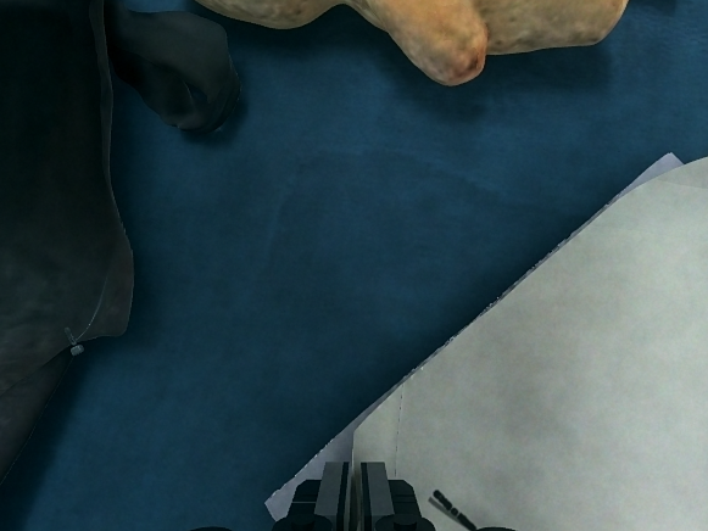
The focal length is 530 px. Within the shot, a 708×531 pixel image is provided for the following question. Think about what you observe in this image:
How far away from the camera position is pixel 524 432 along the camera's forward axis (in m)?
0.179

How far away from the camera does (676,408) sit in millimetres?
187

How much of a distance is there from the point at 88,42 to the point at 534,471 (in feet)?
0.863

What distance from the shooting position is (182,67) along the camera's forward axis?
24.2 cm

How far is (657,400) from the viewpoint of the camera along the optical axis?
0.618 ft

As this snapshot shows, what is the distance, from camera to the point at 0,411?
0.582ft

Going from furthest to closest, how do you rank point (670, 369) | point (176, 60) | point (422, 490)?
1. point (176, 60)
2. point (670, 369)
3. point (422, 490)

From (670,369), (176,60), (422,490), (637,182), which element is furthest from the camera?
(176,60)

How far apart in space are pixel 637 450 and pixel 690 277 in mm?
72

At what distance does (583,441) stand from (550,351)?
32 millimetres

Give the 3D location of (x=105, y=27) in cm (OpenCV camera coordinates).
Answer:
(-11.4, -10.9, 24.1)

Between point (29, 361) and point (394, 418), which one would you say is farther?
point (29, 361)

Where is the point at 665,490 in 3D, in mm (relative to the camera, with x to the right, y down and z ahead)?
(104, 75, 176)

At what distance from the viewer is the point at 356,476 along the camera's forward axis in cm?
15.3

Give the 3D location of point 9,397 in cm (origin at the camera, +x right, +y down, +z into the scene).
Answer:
(-11.6, 4.4, 17.9)

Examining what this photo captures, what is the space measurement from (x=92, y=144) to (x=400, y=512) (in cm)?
19.9

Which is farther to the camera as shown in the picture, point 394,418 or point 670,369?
point 670,369

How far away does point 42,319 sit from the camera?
0.208 metres

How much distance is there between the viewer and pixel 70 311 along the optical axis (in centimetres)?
20.9

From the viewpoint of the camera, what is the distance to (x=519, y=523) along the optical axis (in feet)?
0.555

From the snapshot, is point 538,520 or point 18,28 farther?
point 18,28

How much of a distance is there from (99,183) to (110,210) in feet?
0.050

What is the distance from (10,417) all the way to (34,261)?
0.222 feet
